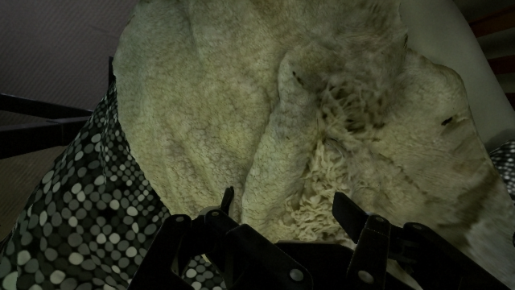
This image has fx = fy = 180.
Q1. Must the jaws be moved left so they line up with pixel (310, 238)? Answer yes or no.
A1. no

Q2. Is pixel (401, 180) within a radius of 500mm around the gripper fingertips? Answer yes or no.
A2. yes

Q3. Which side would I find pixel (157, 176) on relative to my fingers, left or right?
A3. left

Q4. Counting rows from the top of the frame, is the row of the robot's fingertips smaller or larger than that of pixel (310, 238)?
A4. smaller

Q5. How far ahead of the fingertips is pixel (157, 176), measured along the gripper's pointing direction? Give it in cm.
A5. around 17.2cm

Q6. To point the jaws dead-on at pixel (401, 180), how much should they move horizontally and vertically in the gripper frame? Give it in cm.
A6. right: 21.9cm; down: 3.9cm

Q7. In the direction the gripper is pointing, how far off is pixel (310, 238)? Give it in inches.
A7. around 3.8in

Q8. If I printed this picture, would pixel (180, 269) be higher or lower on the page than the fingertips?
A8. lower

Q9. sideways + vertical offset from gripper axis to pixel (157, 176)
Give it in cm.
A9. left: 20.3cm; down: 4.7cm

